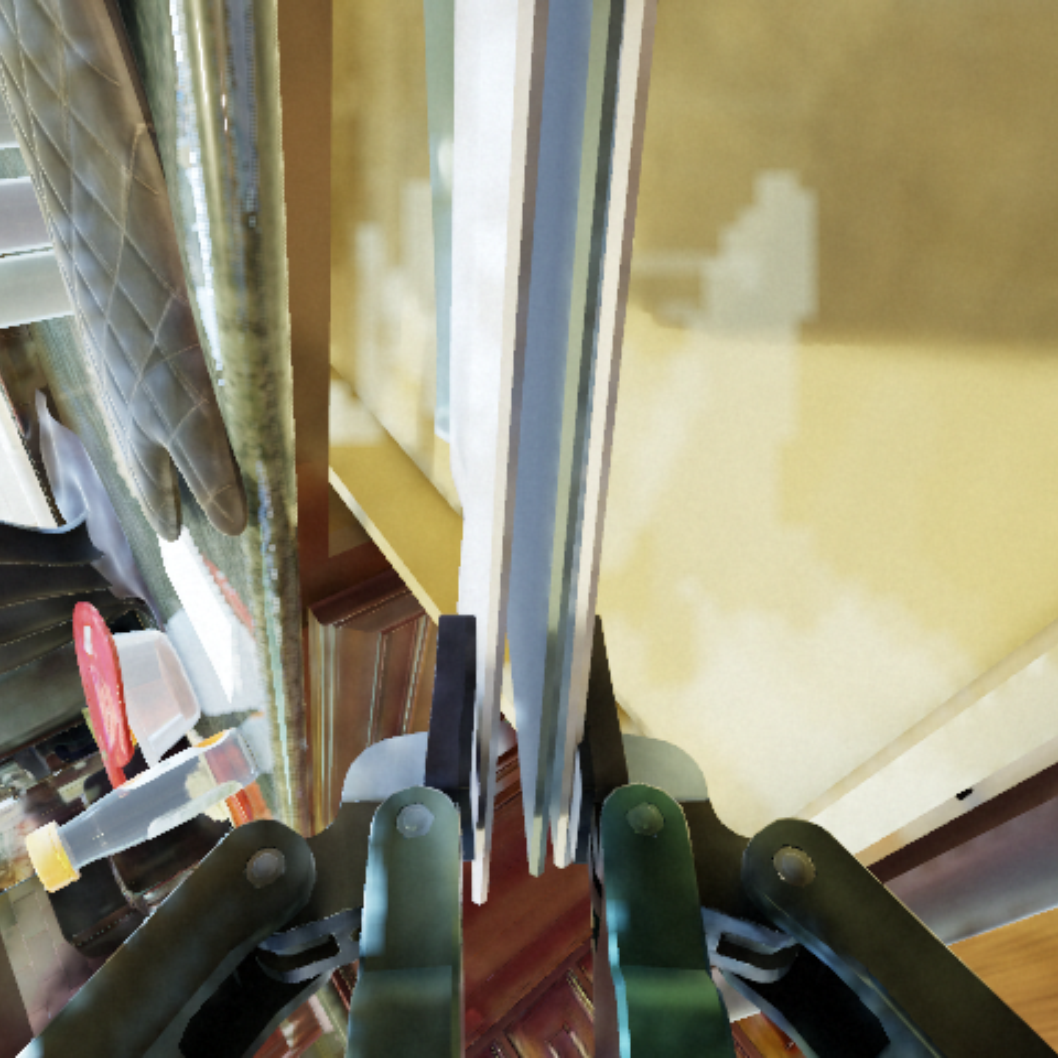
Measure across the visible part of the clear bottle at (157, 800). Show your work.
Physical size ~ 5.5 cm
Edges: (143, 771), (171, 827)
Apparent size = sqrt((171 - 143)**2 + (827 - 771)**2) = 63 px
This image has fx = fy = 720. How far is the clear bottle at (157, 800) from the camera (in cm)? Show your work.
Distance from the camera = focal length * physical size / apparent size = 720 * 5.5 / 63 = 62.9 cm
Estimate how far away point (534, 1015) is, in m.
1.220
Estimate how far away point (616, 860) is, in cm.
9.4
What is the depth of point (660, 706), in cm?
40.5
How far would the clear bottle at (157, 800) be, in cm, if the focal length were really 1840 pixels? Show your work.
Distance from the camera = focal length * physical size / apparent size = 1840 * 5.5 / 63 = 160.6 cm
